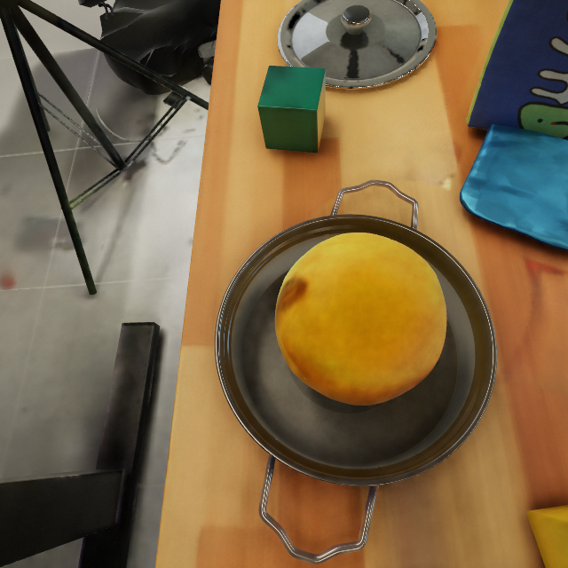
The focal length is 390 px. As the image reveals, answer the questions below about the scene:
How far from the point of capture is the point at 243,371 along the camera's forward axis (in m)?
0.162

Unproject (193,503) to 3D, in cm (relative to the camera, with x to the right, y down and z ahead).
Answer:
(-3.5, 8.5, 15.0)

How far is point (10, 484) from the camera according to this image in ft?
1.394

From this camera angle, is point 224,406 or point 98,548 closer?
point 224,406

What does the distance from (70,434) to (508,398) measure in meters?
0.795

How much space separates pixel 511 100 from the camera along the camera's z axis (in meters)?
0.180

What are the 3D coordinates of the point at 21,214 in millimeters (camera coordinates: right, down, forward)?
(-645, -171, 955)

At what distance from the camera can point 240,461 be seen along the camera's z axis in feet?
0.506

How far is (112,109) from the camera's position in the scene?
1072mm

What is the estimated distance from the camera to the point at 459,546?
137 mm

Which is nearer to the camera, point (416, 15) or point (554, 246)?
point (554, 246)

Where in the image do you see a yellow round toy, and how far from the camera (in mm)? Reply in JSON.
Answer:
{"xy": [383, 309], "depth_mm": 111}

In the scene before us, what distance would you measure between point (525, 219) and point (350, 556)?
15.6 centimetres

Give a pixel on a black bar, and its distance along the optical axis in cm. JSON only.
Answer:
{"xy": [66, 514], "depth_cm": 51.3}

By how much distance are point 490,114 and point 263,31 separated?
0.518ft

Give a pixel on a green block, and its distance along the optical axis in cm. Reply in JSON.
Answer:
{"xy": [301, 122], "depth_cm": 19.4}

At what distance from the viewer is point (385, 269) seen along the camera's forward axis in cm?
11.7

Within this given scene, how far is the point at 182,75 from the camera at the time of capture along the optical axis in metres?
1.039

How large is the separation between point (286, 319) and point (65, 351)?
823 millimetres

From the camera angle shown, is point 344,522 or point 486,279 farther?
point 486,279
